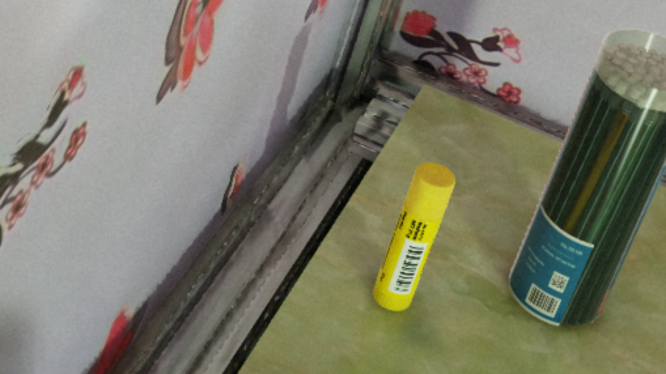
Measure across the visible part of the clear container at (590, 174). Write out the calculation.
Actual span ≈ 6.6 cm
Opposite edges: (545, 183), (640, 224)
Apparent span = sqrt((640 - 545)^2 + (224 - 183)^2) = 103 px
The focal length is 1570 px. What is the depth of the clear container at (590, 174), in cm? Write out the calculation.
Depth = focal length * actual span / apparent span = 1570 * 6.6 / 103 = 100.6 cm
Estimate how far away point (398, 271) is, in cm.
99.5
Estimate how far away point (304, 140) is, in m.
1.238
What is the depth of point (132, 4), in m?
0.745
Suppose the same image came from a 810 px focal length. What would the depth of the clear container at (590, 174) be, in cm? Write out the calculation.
Depth = focal length * actual span / apparent span = 810 * 6.6 / 103 = 51.9 cm
